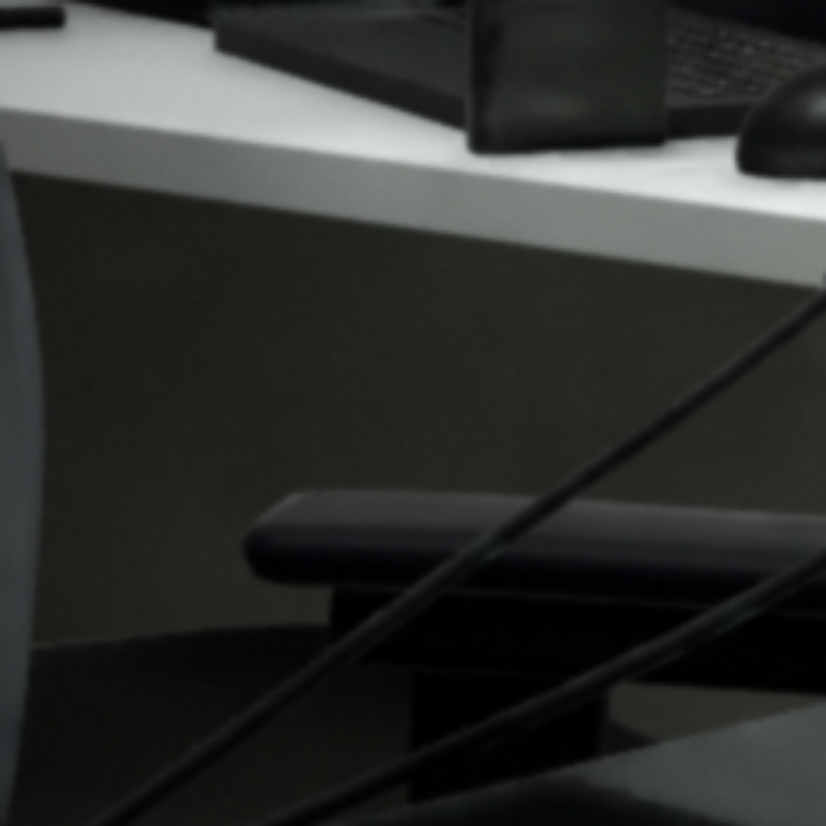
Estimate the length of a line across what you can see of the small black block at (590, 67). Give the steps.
True span ≈ 8.0 cm
Edge pixels: (466, 72), (668, 64)
Span in the image = √((668 − 466)² + (72 − 64)²) = 202 px
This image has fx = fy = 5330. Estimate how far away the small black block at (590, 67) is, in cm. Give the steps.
Depth = focal length × true span ÷ span in the image = 5330 × 8.0 ÷ 202 = 211.1 cm
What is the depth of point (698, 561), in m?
1.59
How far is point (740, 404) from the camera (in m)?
2.93
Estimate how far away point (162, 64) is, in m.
2.23
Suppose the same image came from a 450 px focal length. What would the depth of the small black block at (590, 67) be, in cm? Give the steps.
Depth = focal length × true span ÷ span in the image = 450 × 8.0 ÷ 202 = 17.8 cm
